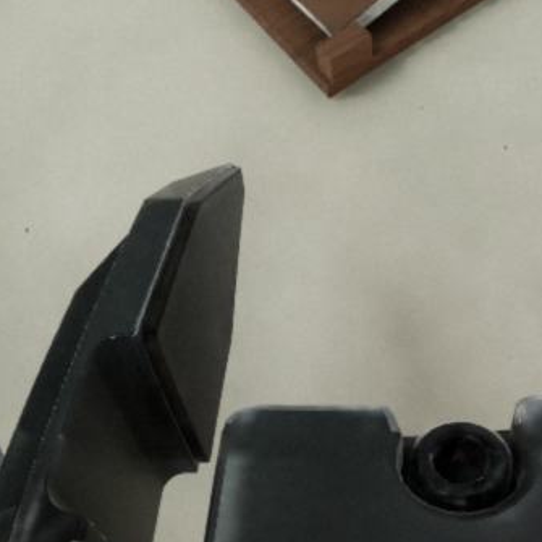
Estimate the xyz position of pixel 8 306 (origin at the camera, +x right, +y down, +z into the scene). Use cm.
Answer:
(-7.4, 1.2, 16.2)

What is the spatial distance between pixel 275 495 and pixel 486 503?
0.010 meters

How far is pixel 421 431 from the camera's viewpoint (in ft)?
0.432

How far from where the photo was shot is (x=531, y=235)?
0.462 feet

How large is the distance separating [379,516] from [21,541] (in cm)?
3.4

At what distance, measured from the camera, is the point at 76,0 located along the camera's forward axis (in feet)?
0.656

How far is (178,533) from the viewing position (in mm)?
134

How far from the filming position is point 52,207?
170 millimetres

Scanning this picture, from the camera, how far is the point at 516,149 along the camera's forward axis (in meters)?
0.149

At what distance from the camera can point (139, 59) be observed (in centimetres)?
18.3

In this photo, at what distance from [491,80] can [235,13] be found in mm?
84

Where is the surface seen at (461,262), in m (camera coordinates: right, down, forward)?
(0.046, -0.001, 0.142)

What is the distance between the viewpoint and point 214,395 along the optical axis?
0.086 metres

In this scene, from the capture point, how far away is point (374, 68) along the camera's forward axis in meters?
0.165

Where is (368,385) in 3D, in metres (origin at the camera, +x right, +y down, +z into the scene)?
(0.022, 0.027, 0.138)
